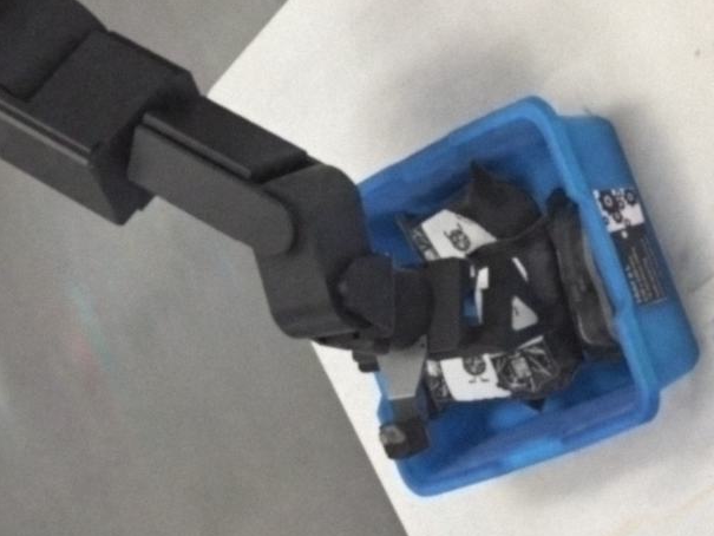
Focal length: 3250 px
Query: Which one's further back, the surface at (x=681, y=60) or the surface at (x=220, y=86)?
Result: The surface at (x=220, y=86).
Query: The surface at (x=224, y=296) — depth?
Result: 4.16 meters.
Query: How do the surface at (x=256, y=499) and the surface at (x=462, y=26) compare, which is closer to the camera?
Result: The surface at (x=462, y=26).
Query: Tell me the distance between the camera and the surface at (x=471, y=162).
Result: 2.38 meters.
Query: the depth at the surface at (x=672, y=79)?
Result: 2.24 meters.
